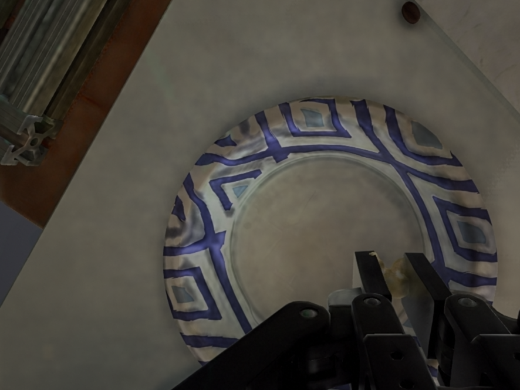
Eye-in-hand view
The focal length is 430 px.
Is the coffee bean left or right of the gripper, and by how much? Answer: right 0.8 inches
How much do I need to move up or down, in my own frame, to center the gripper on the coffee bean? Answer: up 4.2 inches
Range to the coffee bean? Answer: around 8.5 inches
